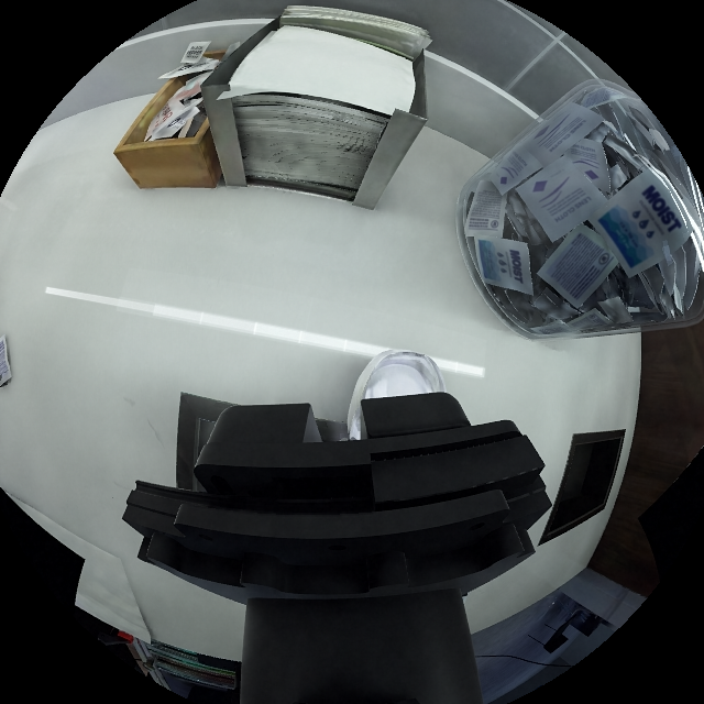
the metal napkin holder near (350, 70) depth value: 0.105 m
nearest to cam (the sugar packet near (180, 107)|the surface at (323, 484)): the surface at (323, 484)
the surface at (136, 308) distance from lens: 0.168 m
camera proximity the surface at (208, 109) vs the surface at (474, 94): the surface at (208, 109)
